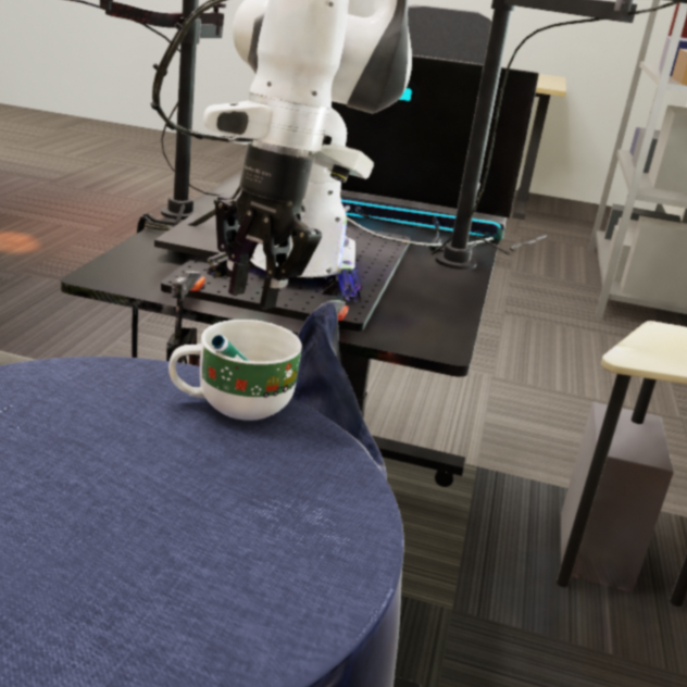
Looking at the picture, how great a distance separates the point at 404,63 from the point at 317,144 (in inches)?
5.69

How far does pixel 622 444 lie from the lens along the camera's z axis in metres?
1.94

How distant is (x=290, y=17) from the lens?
0.84 meters

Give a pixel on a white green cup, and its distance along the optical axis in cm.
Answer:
(248, 387), 96.1 cm

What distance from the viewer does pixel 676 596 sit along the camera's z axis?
197.0cm

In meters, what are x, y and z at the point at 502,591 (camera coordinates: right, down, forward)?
(0.352, 0.553, 1.934)

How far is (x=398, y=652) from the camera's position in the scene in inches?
67.64

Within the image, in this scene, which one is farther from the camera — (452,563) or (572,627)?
(452,563)

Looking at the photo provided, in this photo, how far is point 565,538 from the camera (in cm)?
206.7

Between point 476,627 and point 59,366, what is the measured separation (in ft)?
3.74

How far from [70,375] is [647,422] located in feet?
4.81

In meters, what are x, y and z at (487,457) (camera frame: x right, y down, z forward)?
(0.406, 0.322, 2.458)

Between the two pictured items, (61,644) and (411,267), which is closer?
(61,644)

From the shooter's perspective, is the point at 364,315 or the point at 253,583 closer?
the point at 253,583

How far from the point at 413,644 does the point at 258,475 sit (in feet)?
3.24

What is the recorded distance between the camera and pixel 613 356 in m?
1.76

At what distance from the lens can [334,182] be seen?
1243 mm

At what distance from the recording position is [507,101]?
154.5 centimetres
